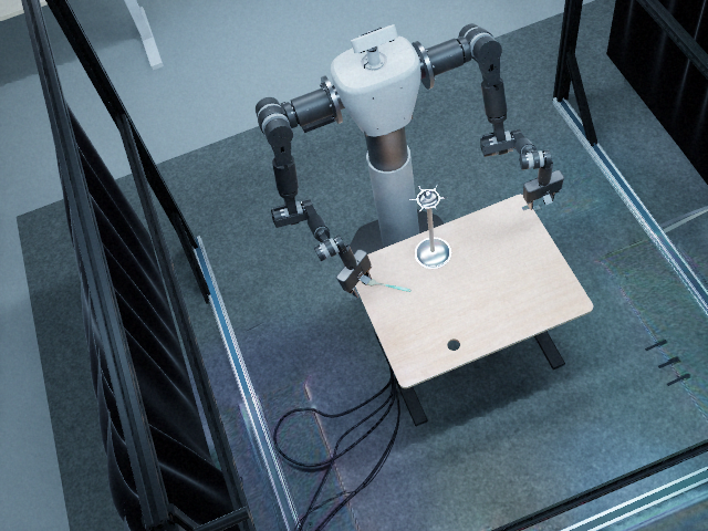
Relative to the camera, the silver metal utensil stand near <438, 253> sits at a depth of 10.7 ft.
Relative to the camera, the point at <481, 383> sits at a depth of 11.8 ft.
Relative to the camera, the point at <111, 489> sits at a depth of 7.3 ft.
